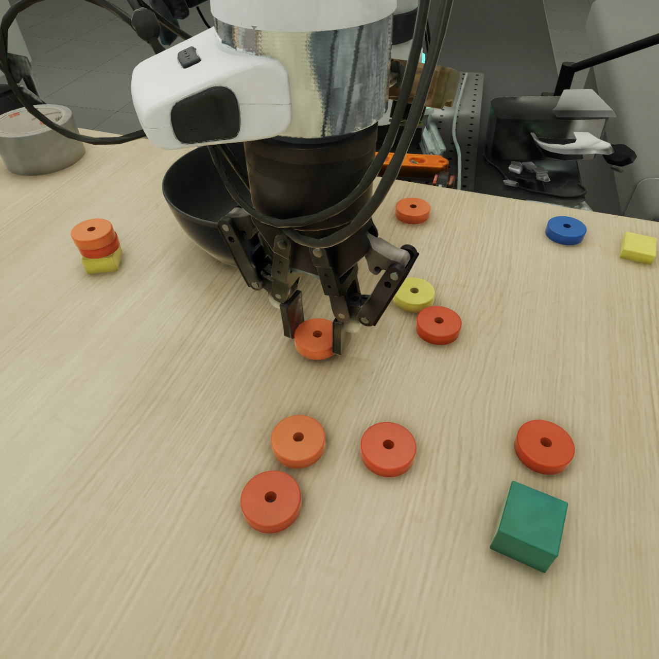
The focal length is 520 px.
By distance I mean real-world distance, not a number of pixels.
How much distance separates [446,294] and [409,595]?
0.839ft

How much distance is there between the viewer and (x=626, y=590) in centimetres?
28.2

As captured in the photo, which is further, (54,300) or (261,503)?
(54,300)

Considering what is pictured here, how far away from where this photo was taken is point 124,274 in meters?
0.485

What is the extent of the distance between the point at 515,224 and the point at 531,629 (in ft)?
1.258

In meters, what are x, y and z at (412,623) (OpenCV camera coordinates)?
(0.044, 0.155, 0.272)

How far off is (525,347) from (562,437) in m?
0.091

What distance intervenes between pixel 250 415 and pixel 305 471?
0.198 ft

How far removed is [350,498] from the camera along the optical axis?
322mm

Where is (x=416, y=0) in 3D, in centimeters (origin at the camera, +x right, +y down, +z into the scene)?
(11.7, -44.1, 69.1)

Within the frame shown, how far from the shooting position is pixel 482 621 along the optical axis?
27.2 cm

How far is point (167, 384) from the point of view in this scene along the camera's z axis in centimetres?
38.9

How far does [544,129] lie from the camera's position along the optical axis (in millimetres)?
750

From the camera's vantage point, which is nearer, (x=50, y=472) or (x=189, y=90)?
(x=189, y=90)

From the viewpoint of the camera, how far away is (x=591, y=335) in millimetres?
418

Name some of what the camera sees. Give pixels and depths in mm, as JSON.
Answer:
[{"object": "green cube", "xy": [532, 535], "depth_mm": 279}, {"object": "red ring", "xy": [430, 319], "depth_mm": 420}]

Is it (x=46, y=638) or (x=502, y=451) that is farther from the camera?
(x=502, y=451)

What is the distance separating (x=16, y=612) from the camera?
0.279 metres
